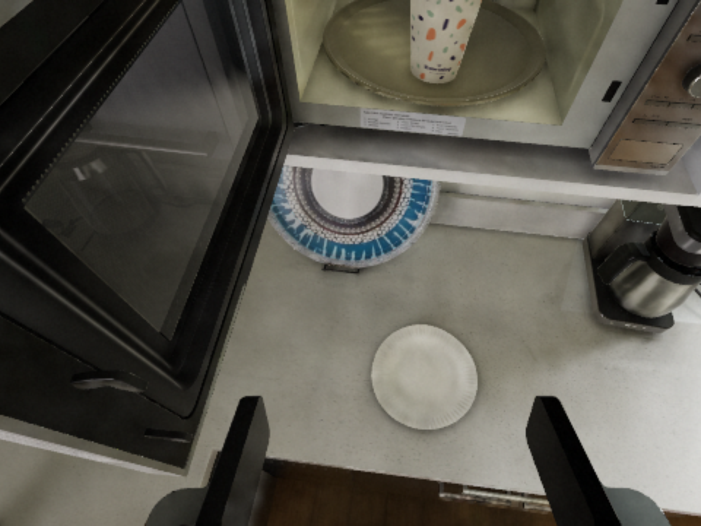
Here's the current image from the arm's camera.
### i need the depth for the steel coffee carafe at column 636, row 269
810 mm

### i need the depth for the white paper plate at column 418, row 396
824 mm

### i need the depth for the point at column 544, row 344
878 mm

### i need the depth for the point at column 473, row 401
815 mm

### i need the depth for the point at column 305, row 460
768 mm

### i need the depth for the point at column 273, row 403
831 mm

